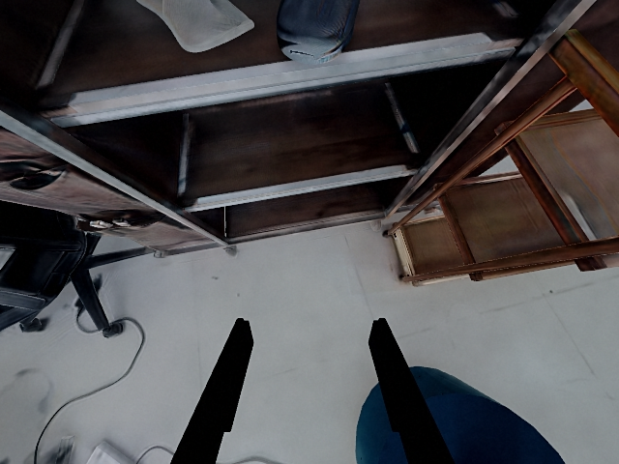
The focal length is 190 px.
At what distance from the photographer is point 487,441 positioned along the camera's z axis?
526 mm

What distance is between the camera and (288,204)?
0.89 metres

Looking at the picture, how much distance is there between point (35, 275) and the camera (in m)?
0.57

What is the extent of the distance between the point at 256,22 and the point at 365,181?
417 millimetres

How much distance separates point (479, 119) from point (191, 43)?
524 millimetres

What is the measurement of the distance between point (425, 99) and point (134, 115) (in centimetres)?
66.7

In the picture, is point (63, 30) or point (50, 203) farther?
point (50, 203)

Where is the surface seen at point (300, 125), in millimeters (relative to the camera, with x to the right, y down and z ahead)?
(-31, -358, 632)

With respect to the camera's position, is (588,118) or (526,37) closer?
(526,37)

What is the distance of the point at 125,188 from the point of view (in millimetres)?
395

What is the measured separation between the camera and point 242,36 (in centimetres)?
30.3

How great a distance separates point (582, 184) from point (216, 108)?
957mm

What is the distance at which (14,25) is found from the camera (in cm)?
26.8

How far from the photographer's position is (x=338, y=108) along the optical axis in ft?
2.13

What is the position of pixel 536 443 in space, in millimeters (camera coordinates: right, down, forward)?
(627, 584, 522)

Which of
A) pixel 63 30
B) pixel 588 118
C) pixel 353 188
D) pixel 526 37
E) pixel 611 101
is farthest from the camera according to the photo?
pixel 353 188

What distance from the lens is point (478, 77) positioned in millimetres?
378

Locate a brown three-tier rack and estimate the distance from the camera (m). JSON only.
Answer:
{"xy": [583, 215], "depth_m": 0.327}
